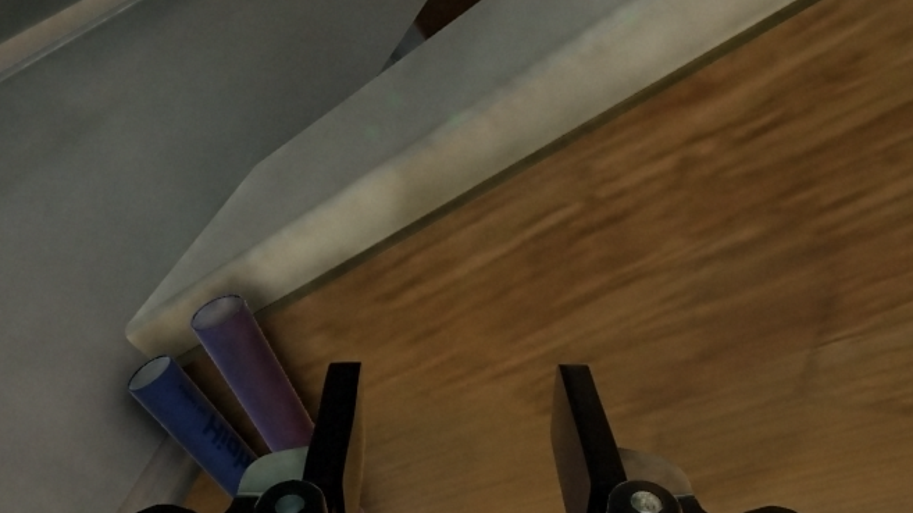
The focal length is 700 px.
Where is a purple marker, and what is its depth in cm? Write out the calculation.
Position in the image: (211, 321)
Endpoints: (231, 389), (279, 361)
Apparent span = √((279 - 231)² + (389 - 361)²) = 56 px
True span ≈ 1.8 cm
Depth = focal length · true span / apparent span = 700 · 1.8 / 56 = 22.5 cm
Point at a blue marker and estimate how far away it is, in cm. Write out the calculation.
Position in the image: (181, 392)
Endpoints: (178, 442), (214, 407)
Apparent span = √((214 - 178)² + (442 - 407)²) = 50 px
True span ≈ 1.8 cm
Depth = focal length · true span / apparent span = 700 · 1.8 / 50 = 25.2 cm
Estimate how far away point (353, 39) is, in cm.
51.5
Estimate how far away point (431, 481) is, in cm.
27.9
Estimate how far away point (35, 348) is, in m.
0.242
